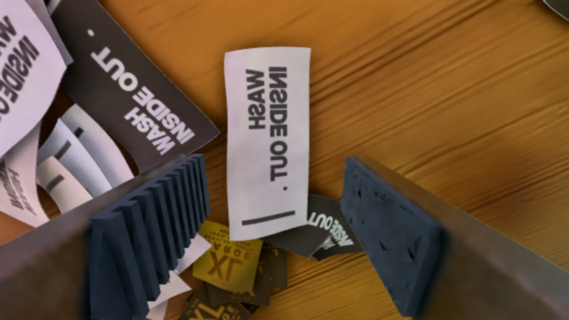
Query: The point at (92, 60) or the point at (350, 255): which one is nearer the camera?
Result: point at (92, 60)
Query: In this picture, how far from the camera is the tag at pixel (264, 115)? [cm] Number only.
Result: 8.6
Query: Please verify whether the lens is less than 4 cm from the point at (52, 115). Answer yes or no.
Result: No
